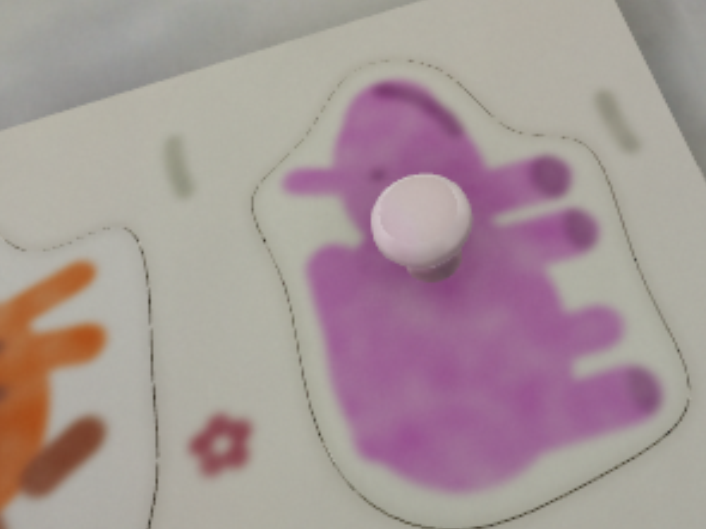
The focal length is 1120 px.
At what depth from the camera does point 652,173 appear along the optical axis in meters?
0.144

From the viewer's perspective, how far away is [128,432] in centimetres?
14.3

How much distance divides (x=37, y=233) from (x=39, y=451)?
0.033 m

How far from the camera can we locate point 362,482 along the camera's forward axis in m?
0.133

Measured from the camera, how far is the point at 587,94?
0.502 feet

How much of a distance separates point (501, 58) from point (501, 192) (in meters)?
0.023

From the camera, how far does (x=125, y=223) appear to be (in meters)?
0.159

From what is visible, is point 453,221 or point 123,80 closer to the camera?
point 453,221

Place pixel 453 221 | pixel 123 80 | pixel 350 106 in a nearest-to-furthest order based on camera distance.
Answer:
pixel 453 221 → pixel 350 106 → pixel 123 80

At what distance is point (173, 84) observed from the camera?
0.558ft

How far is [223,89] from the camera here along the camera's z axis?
0.550ft

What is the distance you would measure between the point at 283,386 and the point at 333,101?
0.044m

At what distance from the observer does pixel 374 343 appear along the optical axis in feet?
0.463

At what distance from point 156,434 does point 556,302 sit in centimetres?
5.1

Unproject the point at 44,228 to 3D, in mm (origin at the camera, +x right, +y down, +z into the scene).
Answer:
(-42, -5, 162)

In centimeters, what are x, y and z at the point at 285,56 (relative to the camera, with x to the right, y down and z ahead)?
(-1.0, -3.1, 16.8)

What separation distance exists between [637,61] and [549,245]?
0.033 m

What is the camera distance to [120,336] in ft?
0.492

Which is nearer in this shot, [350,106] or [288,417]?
[288,417]

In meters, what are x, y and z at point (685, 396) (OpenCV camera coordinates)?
(0.039, 0.016, 0.128)

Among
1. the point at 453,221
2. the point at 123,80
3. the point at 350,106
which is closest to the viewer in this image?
the point at 453,221

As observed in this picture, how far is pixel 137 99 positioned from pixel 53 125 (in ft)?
0.042

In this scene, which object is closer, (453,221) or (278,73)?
(453,221)
